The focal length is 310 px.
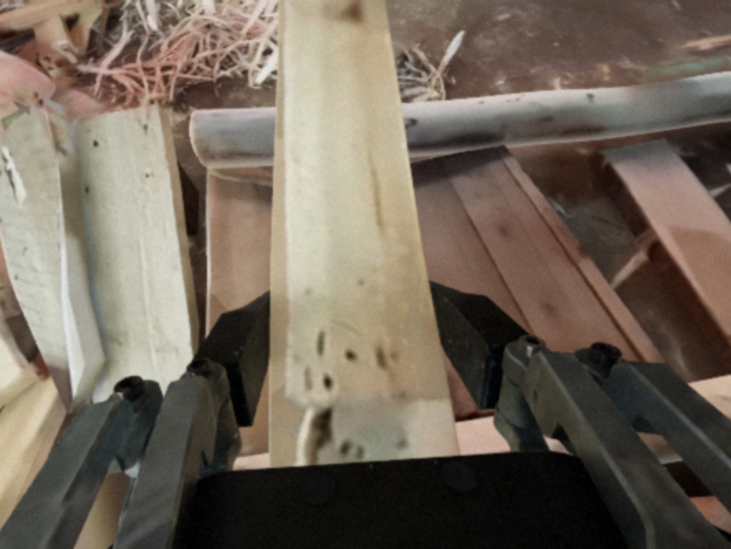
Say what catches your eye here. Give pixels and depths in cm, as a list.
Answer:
- grey weathered board [13,177]: 21.3 cm

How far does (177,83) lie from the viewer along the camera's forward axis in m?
0.37

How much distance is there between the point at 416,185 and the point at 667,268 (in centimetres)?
21.7

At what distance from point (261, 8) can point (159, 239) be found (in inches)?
14.86

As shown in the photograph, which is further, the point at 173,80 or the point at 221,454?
the point at 173,80

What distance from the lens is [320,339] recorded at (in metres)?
0.11

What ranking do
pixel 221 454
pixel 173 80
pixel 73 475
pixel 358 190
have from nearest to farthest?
1. pixel 73 475
2. pixel 221 454
3. pixel 358 190
4. pixel 173 80

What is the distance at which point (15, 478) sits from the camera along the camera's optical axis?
18.9 cm

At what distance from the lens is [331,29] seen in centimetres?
16.1

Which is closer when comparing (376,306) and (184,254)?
(376,306)

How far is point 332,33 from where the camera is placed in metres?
0.16

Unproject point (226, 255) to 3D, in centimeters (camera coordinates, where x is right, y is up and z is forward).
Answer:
(-10.7, 1.4, 23.0)

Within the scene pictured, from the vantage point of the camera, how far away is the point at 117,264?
21.4 cm

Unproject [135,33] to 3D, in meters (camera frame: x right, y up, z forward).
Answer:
(-0.316, 0.329, 0.399)

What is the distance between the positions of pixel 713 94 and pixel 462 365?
39.1 cm

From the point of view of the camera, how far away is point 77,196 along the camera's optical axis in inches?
8.36

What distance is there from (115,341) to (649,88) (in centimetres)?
48.2

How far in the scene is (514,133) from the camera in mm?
277
